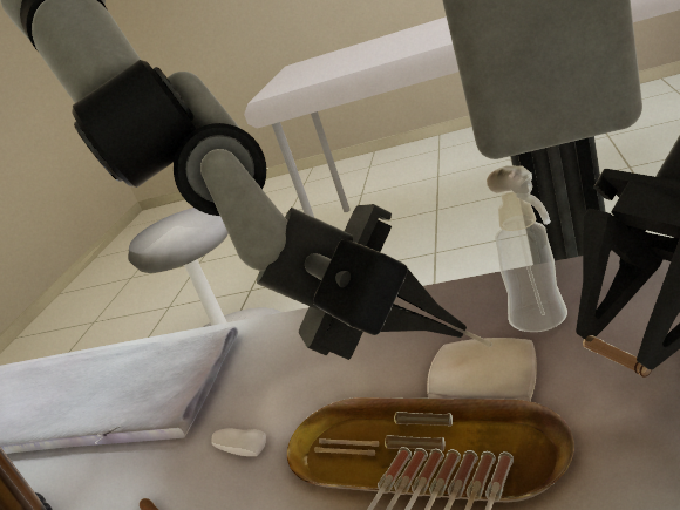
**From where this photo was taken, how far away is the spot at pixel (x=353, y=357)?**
About 60.0 cm

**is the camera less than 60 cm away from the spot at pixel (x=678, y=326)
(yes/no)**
Yes

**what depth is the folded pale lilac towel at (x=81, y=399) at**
About 66.2 cm

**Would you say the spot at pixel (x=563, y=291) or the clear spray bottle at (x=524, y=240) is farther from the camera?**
The spot at pixel (x=563, y=291)

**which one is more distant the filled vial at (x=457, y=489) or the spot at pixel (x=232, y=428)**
The spot at pixel (x=232, y=428)

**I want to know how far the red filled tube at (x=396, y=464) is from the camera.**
About 44.3 cm

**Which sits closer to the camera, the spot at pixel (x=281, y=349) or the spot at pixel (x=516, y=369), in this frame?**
The spot at pixel (x=516, y=369)

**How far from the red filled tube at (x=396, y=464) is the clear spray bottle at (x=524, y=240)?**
About 20.1 cm

